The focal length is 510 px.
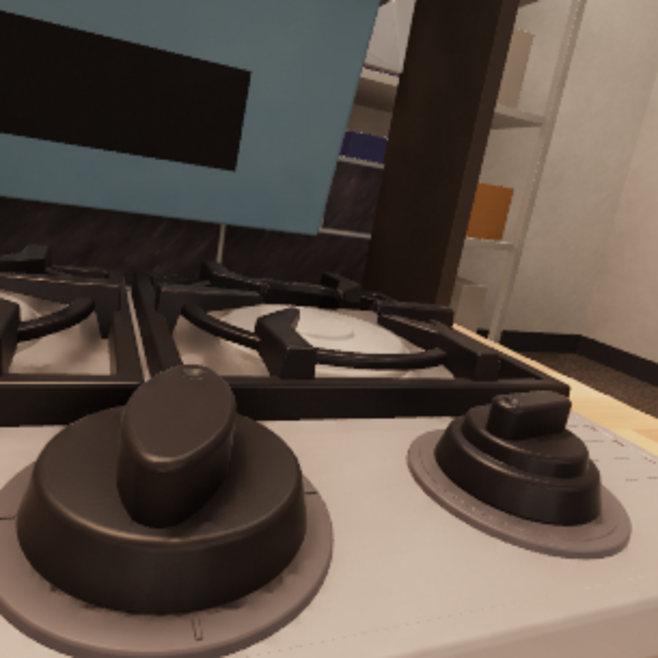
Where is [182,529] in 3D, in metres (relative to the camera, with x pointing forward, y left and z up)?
(0.071, 0.021, -0.028)

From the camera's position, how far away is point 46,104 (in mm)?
211

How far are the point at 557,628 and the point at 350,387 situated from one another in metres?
0.071

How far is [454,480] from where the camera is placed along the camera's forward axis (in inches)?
4.59

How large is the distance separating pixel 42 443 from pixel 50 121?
17.3 centimetres

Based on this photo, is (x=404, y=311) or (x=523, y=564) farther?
(x=404, y=311)

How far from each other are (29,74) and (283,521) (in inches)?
8.77

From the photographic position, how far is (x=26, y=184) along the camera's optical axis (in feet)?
0.728

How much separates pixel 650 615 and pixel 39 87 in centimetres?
26.4

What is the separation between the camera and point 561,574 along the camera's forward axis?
98 mm

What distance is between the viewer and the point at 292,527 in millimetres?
82

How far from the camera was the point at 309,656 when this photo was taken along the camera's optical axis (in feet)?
0.230

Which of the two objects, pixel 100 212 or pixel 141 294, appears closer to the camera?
pixel 141 294

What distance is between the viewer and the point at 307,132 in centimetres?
26.3

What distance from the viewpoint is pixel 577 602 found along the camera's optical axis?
3.59 inches

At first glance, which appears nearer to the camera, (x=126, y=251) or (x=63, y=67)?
(x=63, y=67)

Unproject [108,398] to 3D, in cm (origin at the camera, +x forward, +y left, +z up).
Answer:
(11.5, 5.1, -1.6)
